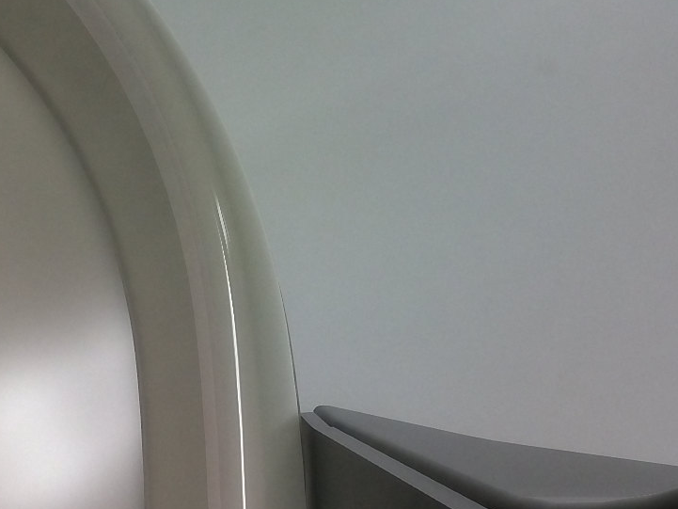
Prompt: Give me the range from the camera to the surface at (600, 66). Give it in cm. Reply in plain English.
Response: Looks like 25.3 centimetres.

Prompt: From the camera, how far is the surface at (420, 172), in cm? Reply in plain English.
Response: About 24.6 centimetres.

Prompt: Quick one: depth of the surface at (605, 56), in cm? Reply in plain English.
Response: Looks like 25.4 centimetres.

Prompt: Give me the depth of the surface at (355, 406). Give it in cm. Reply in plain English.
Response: 23.3 centimetres, roughly.

